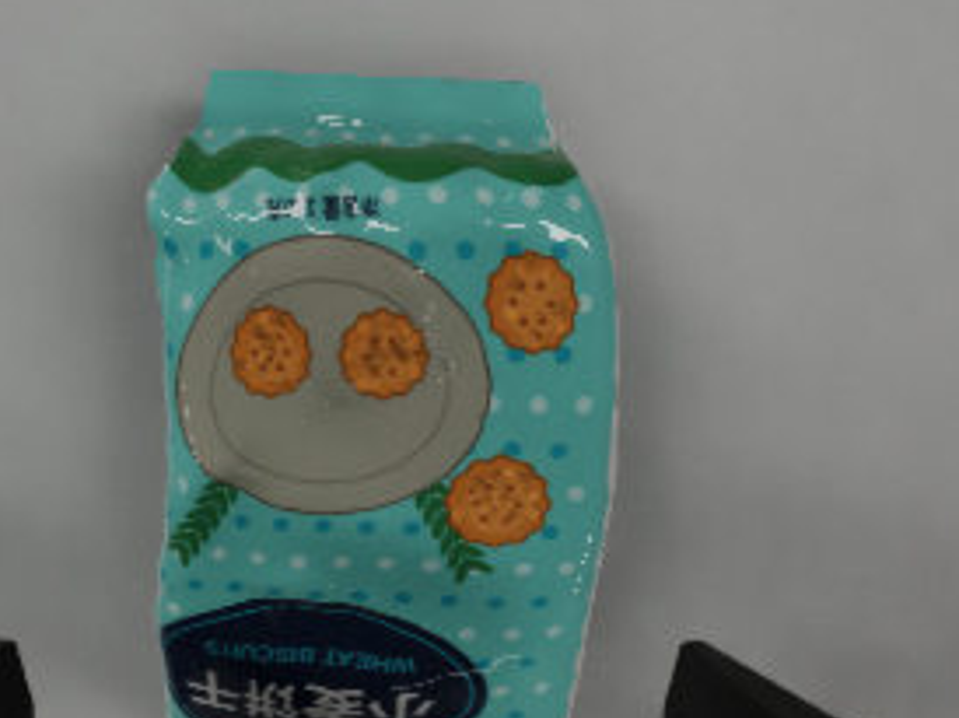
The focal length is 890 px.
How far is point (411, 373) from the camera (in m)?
0.136
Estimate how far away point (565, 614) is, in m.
0.150
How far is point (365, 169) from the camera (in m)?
0.128
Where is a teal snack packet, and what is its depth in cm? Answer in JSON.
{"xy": [337, 337], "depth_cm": 13.3}
